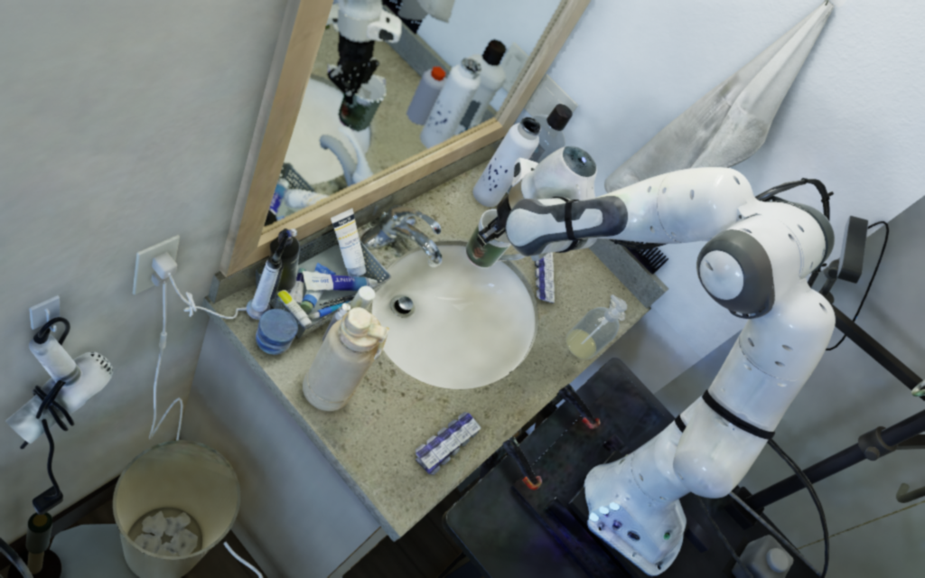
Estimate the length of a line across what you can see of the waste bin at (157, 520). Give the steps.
True span ≈ 26.1 cm
Edge pixels: (113, 508), (239, 508)
Apparent span = 239 − 113 = 126 px
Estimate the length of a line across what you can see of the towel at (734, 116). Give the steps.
True span ≈ 14.7 cm
Edge pixels: (712, 89), (759, 148)
Apparent span = √((759 − 712)² + (148 − 89)²) = 75 px
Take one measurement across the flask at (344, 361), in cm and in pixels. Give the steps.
True span ≈ 9.0 cm
Edge pixels: (321, 345), (364, 375)
Apparent span = √((364 − 321)² + (375 − 345)²) = 52 px
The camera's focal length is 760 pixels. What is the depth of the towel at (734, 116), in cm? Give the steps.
Distance = focal length × true span ÷ apparent span = 760 × 14.7 ÷ 75 = 149.0 cm
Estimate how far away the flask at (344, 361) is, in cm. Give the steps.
Distance = focal length × true span ÷ apparent span = 760 × 9.0 ÷ 52 = 131.5 cm
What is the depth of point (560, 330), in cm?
171.3
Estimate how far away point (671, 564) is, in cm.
148.9
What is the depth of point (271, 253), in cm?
138.0
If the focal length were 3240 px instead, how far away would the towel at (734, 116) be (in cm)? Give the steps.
Distance = focal length × true span ÷ apparent span = 3240 × 14.7 ÷ 75 = 635.0 cm
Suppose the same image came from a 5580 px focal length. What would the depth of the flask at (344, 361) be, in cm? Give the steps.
Distance = focal length × true span ÷ apparent span = 5580 × 9.0 ÷ 52 = 965.8 cm
